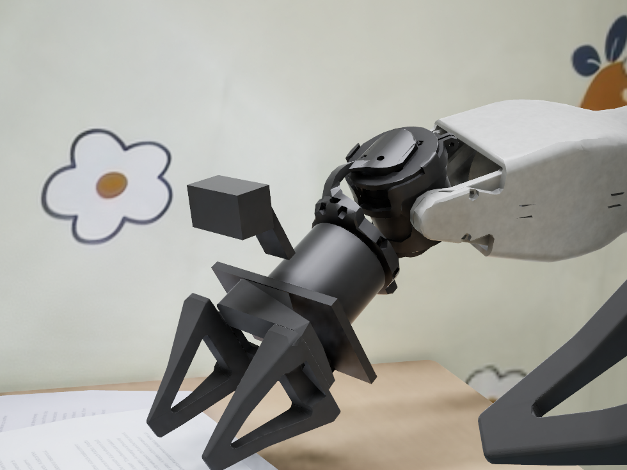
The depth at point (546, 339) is 78.6 centimeters.
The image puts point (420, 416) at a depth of 62.0 centimeters.
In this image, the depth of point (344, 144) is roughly 67.6 centimeters.
